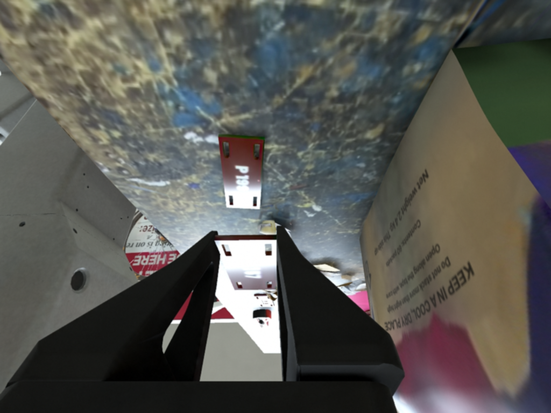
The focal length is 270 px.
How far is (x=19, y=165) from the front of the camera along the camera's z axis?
42.0cm

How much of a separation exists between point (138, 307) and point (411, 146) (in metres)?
0.16

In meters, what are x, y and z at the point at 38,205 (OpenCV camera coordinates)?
(-0.329, -0.001, 0.374)

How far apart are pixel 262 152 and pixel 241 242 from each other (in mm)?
76

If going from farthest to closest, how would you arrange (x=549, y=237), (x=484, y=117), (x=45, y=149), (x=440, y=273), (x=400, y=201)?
1. (x=45, y=149)
2. (x=400, y=201)
3. (x=440, y=273)
4. (x=484, y=117)
5. (x=549, y=237)

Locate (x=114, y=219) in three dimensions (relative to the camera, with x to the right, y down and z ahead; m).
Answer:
(-0.303, 0.024, 0.506)

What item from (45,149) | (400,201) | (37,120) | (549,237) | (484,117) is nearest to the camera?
(549,237)

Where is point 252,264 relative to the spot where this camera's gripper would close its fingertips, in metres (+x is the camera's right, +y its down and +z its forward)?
(0.001, 0.016, 0.017)

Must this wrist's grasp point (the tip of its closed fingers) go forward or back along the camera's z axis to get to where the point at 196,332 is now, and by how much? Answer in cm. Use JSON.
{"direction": "back", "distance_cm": 2.5}

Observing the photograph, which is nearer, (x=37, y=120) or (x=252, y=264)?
(x=252, y=264)

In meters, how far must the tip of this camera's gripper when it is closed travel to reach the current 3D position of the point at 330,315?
0.07

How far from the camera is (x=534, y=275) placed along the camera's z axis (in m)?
0.08

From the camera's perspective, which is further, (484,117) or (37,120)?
(37,120)

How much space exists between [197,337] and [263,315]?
0.49 m

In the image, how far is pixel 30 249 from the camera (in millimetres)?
336

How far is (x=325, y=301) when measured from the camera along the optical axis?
6.3 cm

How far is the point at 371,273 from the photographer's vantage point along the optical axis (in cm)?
23.7

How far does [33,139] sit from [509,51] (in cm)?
61.2

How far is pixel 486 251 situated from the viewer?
10.0cm

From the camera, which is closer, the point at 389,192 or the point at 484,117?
the point at 484,117

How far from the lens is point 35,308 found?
295 millimetres

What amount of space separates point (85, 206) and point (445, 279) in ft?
1.63

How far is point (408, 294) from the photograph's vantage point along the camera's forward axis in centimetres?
16.7

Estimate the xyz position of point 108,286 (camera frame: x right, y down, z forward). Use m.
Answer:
(-0.246, 0.119, 0.397)

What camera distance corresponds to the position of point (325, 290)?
2.68 inches

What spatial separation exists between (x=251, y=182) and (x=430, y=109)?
0.12m

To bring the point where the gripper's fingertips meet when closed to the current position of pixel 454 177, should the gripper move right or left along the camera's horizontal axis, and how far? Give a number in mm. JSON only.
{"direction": "right", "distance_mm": 92}
